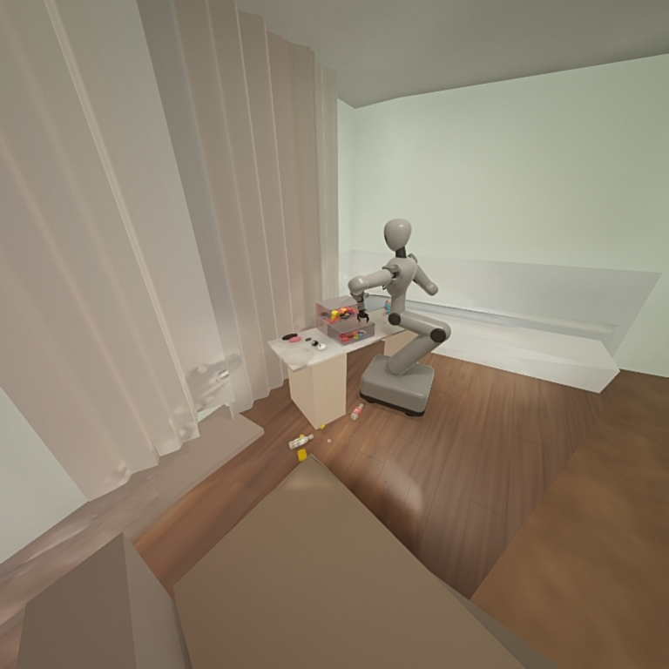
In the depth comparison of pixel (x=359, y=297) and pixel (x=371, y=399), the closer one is pixel (x=359, y=297).
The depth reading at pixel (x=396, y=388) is 6.8 feet.
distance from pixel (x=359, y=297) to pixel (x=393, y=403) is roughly 3.2 feet
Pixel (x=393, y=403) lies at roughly 7.0 feet from the camera.
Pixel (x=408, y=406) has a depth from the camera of 6.9 feet.
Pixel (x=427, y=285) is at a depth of 6.9 feet.
